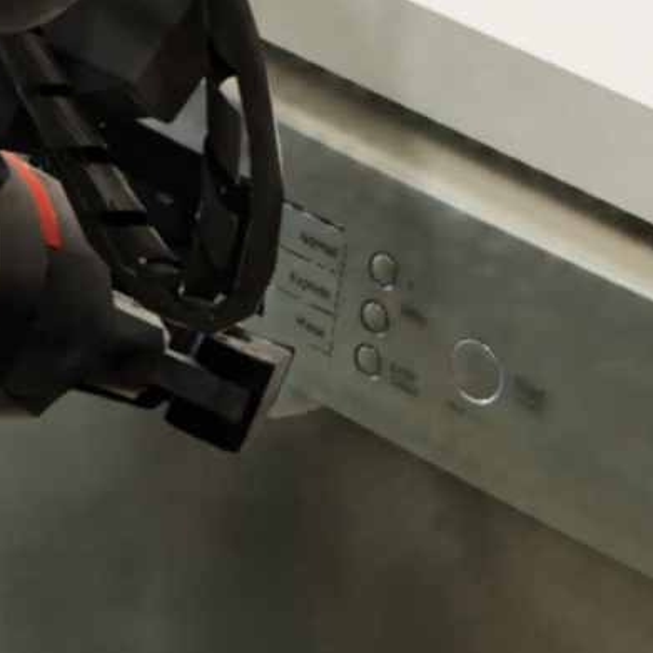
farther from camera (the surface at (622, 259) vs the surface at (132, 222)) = The surface at (622, 259)
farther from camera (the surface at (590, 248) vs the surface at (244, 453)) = The surface at (244, 453)
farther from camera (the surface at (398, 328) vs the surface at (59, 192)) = The surface at (398, 328)
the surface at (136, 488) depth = 102.9 cm
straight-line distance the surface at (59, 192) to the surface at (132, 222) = 5.7 cm
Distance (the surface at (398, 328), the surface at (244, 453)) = 11.9 cm
